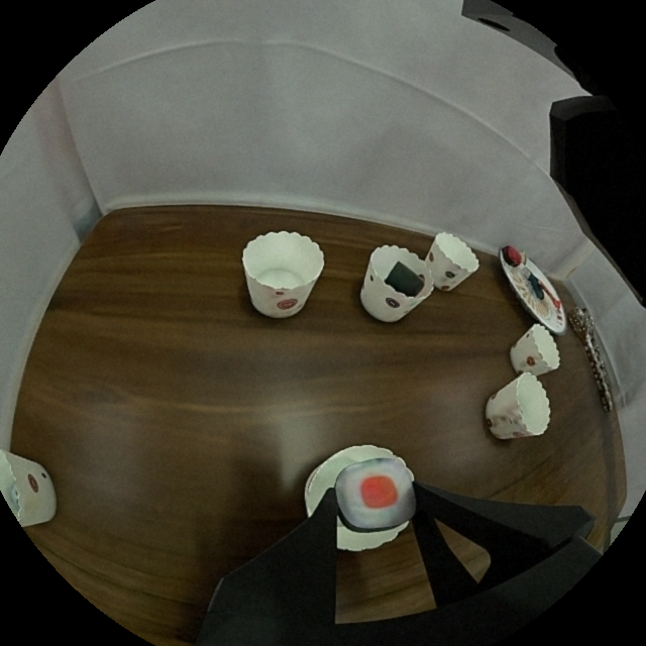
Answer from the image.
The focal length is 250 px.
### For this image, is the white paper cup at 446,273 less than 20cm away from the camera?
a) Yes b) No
b)

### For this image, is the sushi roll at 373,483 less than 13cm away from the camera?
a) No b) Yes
b)

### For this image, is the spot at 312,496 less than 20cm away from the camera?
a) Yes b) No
a)

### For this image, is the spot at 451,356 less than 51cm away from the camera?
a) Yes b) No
a)

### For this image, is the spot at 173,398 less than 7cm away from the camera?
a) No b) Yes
a)

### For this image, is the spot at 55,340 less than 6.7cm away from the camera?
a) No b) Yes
a)

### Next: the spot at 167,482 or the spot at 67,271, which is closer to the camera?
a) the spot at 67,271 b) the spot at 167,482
b)

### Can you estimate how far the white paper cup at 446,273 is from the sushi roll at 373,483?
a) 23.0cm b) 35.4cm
a)

